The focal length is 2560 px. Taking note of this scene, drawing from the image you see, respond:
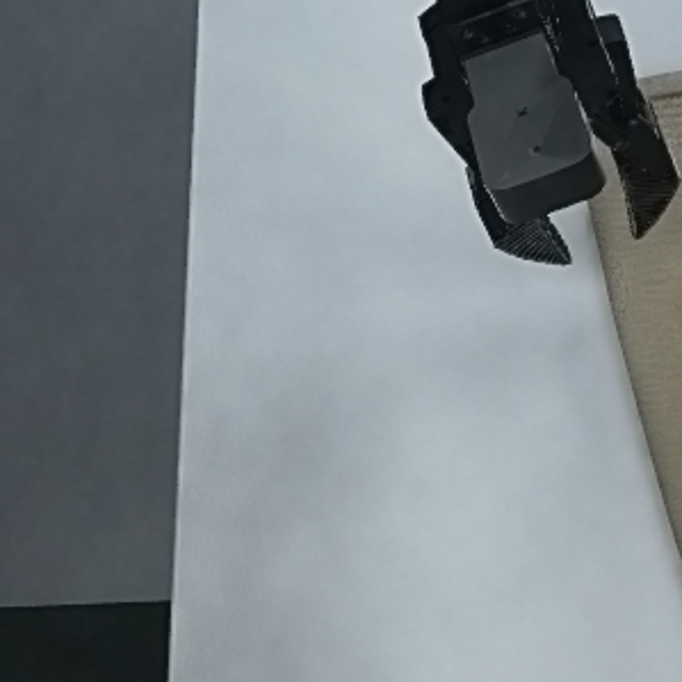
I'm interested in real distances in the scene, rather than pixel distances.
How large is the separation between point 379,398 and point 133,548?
0.958 metres

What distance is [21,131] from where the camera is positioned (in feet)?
8.379

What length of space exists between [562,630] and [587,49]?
0.889ft

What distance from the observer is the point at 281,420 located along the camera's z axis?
129.8 cm

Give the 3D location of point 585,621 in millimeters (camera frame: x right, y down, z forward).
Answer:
(115, 132, 1201)

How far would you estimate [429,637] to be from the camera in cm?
120.7

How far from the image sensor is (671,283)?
4.307 feet

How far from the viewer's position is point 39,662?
5.806 feet

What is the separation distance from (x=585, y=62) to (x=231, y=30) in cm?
36.2

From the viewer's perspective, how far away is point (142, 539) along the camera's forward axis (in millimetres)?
2228

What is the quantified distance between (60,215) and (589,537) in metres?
1.324

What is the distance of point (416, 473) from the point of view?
4.157ft

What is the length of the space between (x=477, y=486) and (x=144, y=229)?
1236mm

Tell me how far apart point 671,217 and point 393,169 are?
0.513ft

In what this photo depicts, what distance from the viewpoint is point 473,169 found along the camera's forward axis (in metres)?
1.229

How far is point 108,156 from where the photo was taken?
251.9 centimetres

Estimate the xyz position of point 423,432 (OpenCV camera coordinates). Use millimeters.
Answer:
(41, 46, 1282)

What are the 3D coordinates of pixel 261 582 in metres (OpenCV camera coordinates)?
(-0.039, 0.117, 1.239)
